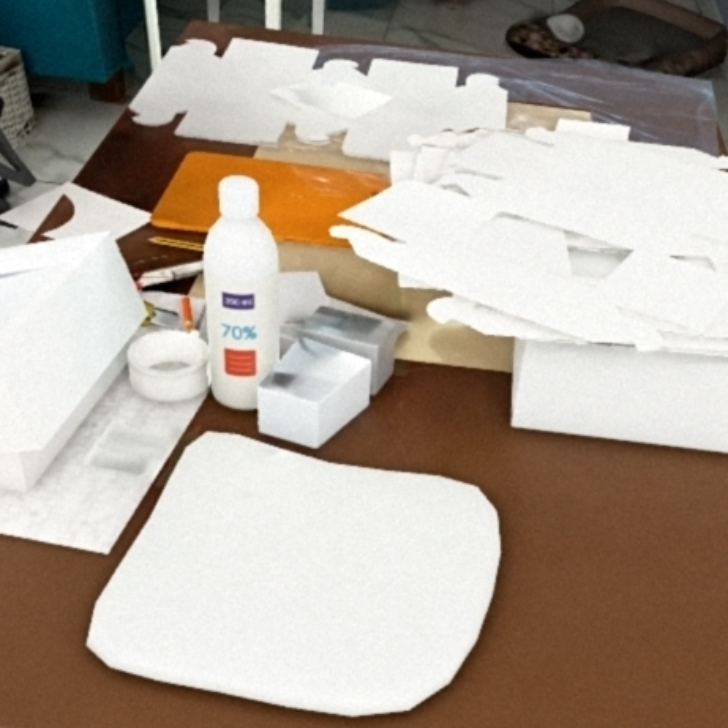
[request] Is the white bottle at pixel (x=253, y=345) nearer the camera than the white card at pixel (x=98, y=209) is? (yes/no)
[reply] yes
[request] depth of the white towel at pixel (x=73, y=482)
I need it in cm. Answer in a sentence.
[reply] The white towel at pixel (x=73, y=482) is at a depth of 76.9 cm.
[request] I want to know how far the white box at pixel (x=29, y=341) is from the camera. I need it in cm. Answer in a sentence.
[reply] From the viewpoint of this photo, the white box at pixel (x=29, y=341) is 73.2 cm away.
